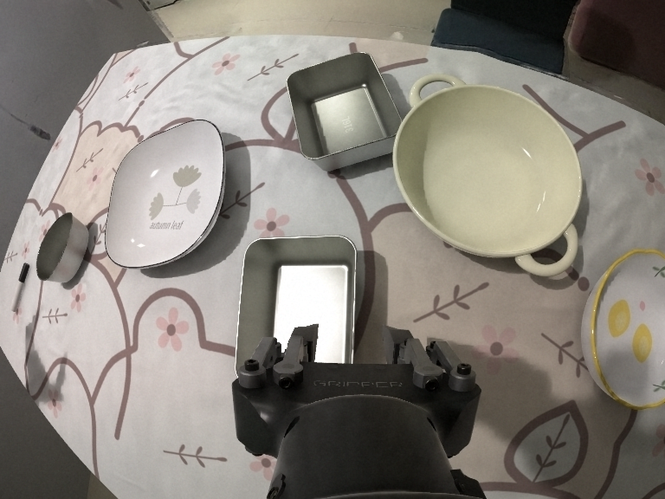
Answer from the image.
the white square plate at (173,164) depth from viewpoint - 39.9 centimetres
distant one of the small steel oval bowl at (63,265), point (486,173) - The small steel oval bowl at (63,265)
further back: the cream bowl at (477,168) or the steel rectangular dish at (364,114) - The steel rectangular dish
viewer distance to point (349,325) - 29.5 centimetres
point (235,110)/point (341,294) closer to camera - Point (341,294)
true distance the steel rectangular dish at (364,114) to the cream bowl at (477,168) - 14.1 centimetres
